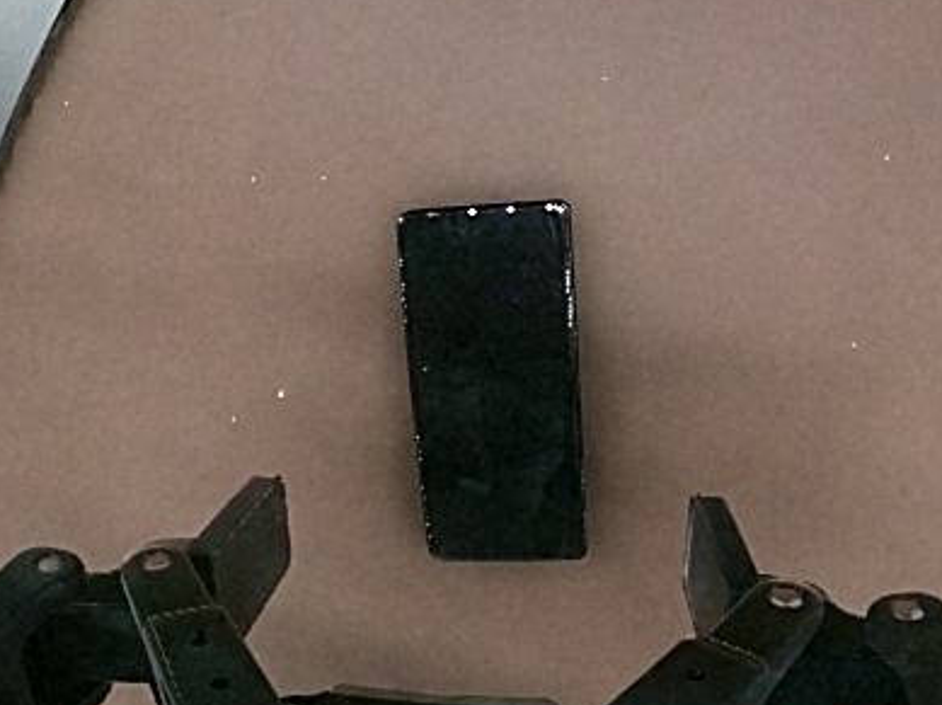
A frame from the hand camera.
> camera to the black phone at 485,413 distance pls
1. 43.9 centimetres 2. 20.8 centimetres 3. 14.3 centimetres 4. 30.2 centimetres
4. 30.2 centimetres
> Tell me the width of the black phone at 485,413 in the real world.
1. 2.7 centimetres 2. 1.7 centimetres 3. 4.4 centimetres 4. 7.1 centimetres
4. 7.1 centimetres
